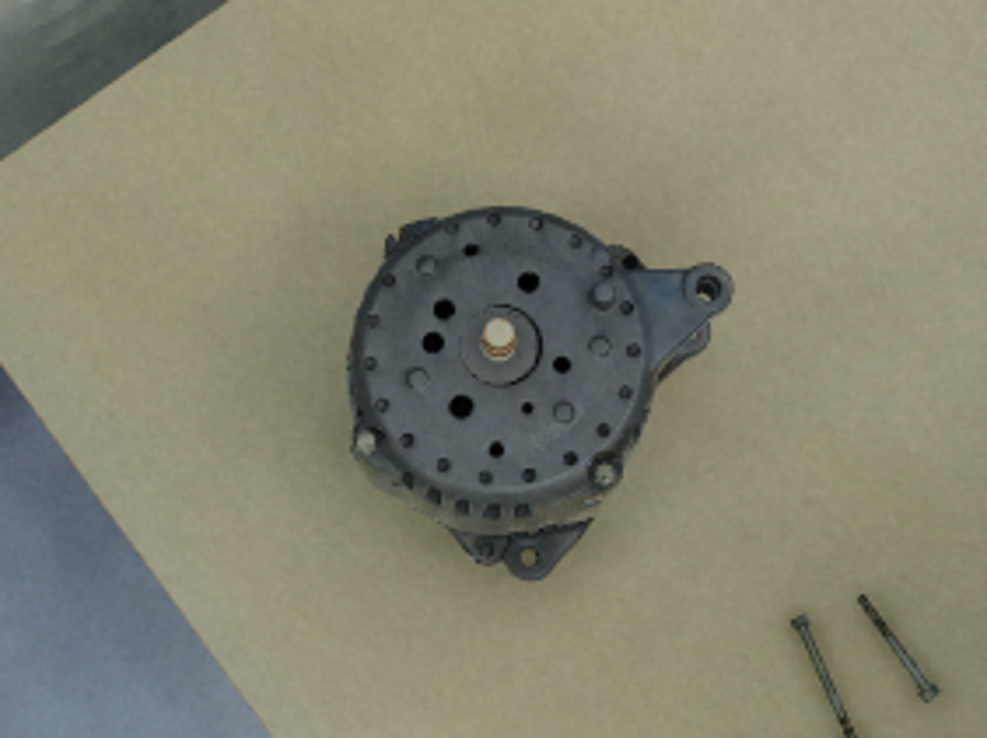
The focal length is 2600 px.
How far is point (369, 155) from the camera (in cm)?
127.1
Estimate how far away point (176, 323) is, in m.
1.243
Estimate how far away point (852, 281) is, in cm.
126.2
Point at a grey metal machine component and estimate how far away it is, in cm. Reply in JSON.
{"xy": [586, 330], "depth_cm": 110.5}
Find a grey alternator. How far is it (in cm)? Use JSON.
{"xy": [470, 536], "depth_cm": 116.3}
